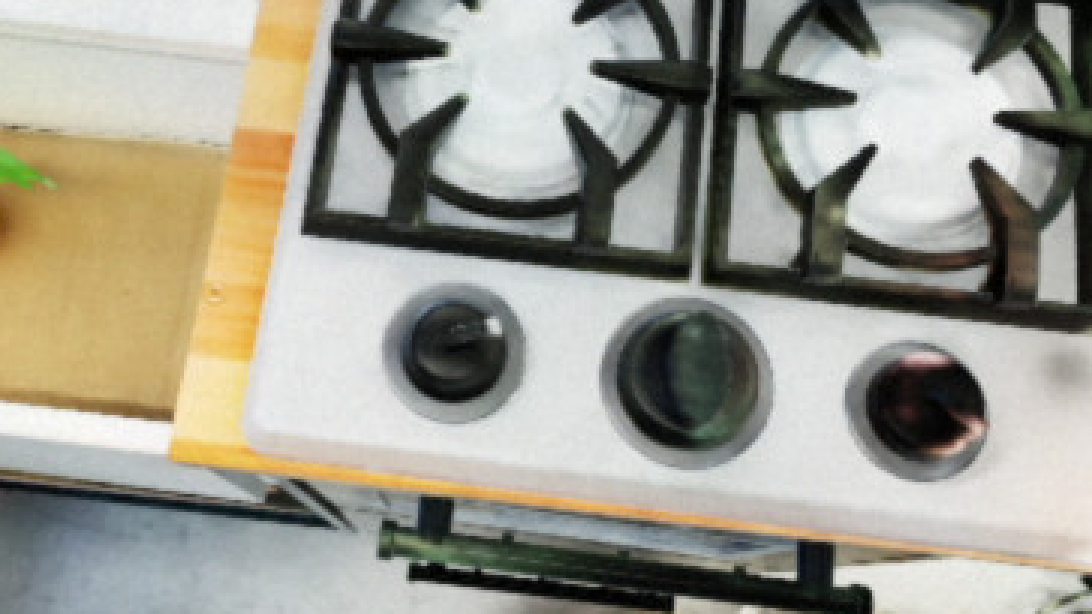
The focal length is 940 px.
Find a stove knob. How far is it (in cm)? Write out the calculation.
Pixel: (937, 401)
Endpoints: (872, 432), (977, 380)
Apparent span = √((977 - 872)² + (432 - 380)²) = 117 px
Actual span ≈ 3.7 cm
Distance = focal length · actual span / apparent span = 940 · 3.7 / 117 = 29.7 cm
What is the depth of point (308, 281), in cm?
32.6
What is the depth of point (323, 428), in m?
0.314
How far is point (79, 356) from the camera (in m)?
0.421
